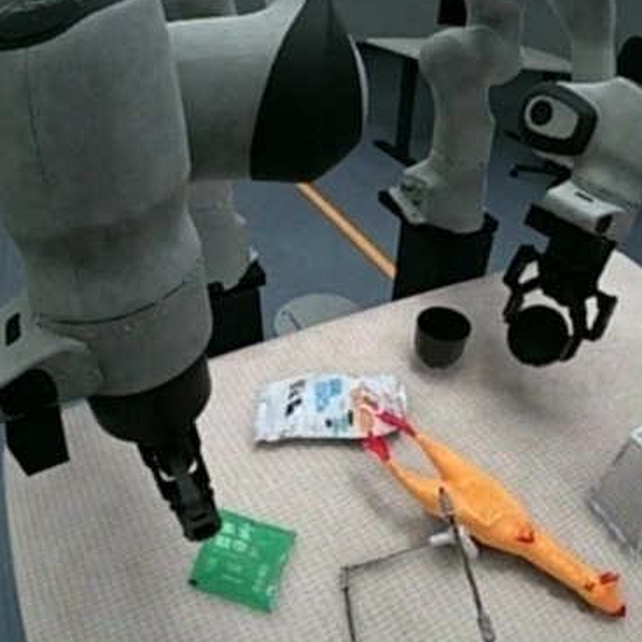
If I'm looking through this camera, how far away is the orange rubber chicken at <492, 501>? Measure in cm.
~47.5cm
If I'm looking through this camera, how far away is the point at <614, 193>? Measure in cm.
~48.5cm
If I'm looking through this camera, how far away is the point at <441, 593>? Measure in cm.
~45.9cm
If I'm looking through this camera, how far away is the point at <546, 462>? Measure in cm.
~58.4cm
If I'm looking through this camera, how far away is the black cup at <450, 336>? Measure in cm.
~73.0cm
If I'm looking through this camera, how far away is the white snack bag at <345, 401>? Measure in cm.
~61.8cm
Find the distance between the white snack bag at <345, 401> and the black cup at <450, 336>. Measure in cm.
~20.6cm
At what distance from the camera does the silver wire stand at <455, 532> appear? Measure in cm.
~36.3cm
